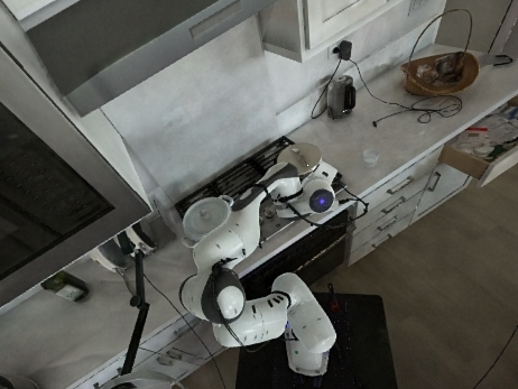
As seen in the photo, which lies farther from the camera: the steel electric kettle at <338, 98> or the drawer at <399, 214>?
the drawer
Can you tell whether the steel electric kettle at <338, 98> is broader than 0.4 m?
no
